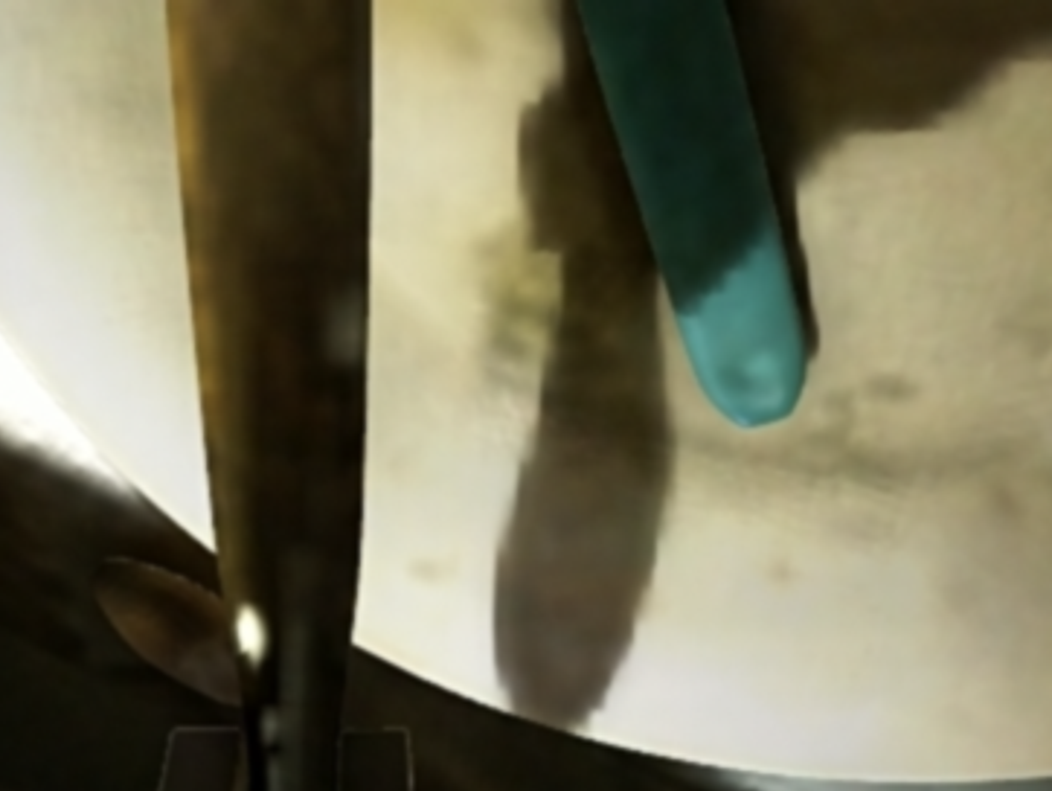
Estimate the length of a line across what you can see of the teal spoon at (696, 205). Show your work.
True size ≈ 1.6 cm
Endpoints: (644, 220), (769, 185)
Apparent size = sqrt((769 - 644)^2 + (220 - 185)^2) = 130 px
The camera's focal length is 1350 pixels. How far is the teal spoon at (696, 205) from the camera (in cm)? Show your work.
Distance = focal length * true size / apparent size = 1350 * 1.6 / 130 = 16.6 cm
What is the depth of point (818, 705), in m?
0.208
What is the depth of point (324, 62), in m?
0.109
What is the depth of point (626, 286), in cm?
18.8
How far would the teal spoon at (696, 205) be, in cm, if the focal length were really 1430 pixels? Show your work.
Distance = focal length * true size / apparent size = 1430 * 1.6 / 130 = 17.6 cm
